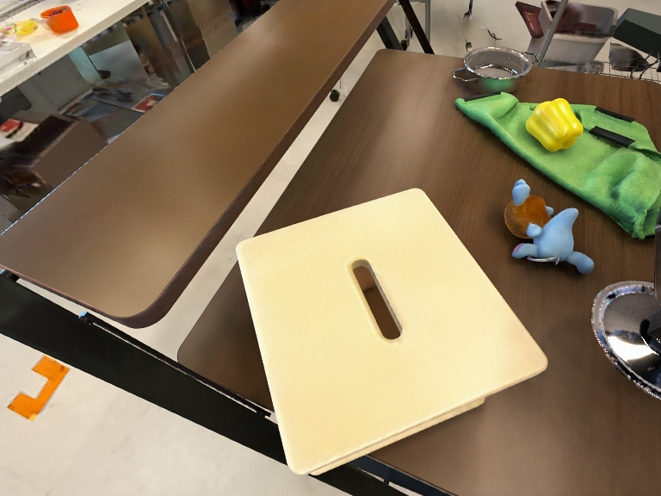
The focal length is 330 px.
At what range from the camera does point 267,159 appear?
0.269 metres

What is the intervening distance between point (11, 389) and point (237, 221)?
85.7 centimetres

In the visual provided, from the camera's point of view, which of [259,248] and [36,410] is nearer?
[259,248]

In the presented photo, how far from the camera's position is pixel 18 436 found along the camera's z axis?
926 millimetres

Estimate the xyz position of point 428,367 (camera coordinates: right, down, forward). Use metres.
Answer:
(0.054, 0.066, 0.184)

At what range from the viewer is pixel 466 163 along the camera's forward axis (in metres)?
0.435

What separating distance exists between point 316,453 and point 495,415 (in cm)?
17.6

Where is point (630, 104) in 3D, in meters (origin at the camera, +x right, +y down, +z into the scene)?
(0.434, -0.207, 0.483)

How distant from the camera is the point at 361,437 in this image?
0.166 meters

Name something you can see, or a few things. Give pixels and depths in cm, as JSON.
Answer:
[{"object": "silver pot", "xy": [506, 72], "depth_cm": 55.1}, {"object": "wooden box", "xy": [427, 321], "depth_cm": 19.9}, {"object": "yellow bell pepper", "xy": [559, 127], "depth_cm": 40.2}]

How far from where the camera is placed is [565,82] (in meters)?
0.526

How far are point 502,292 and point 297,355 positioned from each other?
0.232 meters

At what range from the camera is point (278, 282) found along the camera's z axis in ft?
0.717

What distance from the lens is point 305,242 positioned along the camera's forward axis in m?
0.236

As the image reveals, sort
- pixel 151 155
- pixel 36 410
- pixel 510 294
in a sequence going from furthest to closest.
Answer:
pixel 36 410
pixel 510 294
pixel 151 155

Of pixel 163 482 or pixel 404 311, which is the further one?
pixel 163 482

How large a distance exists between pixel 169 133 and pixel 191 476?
2.941 ft

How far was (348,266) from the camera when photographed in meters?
0.223
